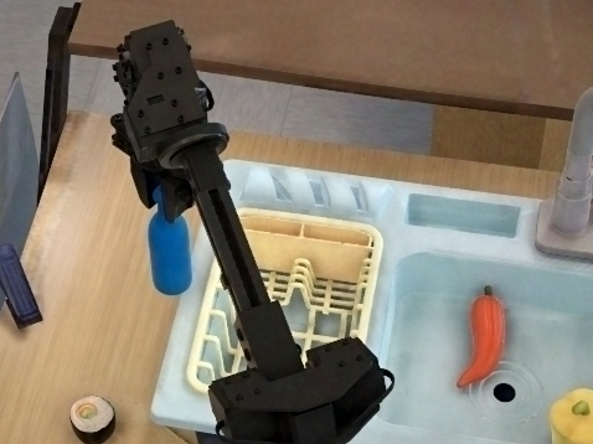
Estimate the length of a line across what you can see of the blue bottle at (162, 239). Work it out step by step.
True size: about 3.2 cm
Edge pixels: (147, 241), (189, 238)
Size in the image = sqrt((189 - 147)^2 + (241 - 238)^2) = 42 px
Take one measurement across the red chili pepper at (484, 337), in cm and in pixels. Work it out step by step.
True size: about 7.3 cm
Edge pixels: (477, 381), (492, 296)
Size in the image = sqrt((492 - 477)^2 + (381 - 296)^2) = 86 px
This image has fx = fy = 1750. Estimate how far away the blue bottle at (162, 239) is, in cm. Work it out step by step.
Depth = focal length * true size / size in the image = 1750 * 3.2 / 42 = 133.3 cm
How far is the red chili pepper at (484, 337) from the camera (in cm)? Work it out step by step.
Depth = focal length * true size / size in the image = 1750 * 7.3 / 86 = 148.5 cm
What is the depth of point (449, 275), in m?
1.434
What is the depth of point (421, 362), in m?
1.420
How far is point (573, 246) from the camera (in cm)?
140.1
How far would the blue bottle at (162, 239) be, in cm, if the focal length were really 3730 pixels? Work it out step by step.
Depth = focal length * true size / size in the image = 3730 * 3.2 / 42 = 284.2 cm
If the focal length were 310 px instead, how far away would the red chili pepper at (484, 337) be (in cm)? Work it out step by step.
Depth = focal length * true size / size in the image = 310 * 7.3 / 86 = 26.3 cm
